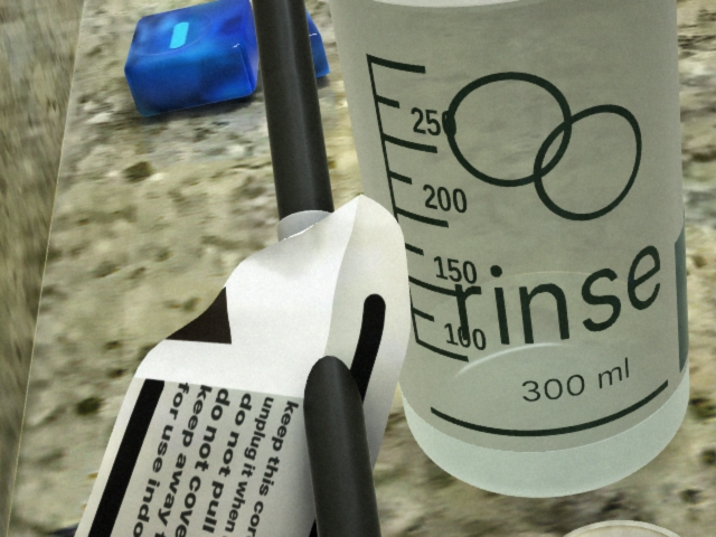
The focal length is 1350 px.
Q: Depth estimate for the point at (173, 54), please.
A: It's 16.3 inches away.
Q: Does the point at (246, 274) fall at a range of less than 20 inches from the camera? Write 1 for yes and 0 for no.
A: 1
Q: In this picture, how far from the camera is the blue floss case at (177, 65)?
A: The depth is 16.2 inches.
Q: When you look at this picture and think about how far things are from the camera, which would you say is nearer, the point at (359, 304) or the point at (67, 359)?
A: That's the point at (359, 304).
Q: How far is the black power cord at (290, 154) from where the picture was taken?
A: I'd estimate 7.7 inches.
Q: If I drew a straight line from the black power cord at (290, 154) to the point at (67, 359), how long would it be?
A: Approximately 5.7 inches.
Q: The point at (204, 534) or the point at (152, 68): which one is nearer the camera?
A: It's the point at (204, 534).
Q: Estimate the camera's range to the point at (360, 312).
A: Its depth is about 7.2 inches.
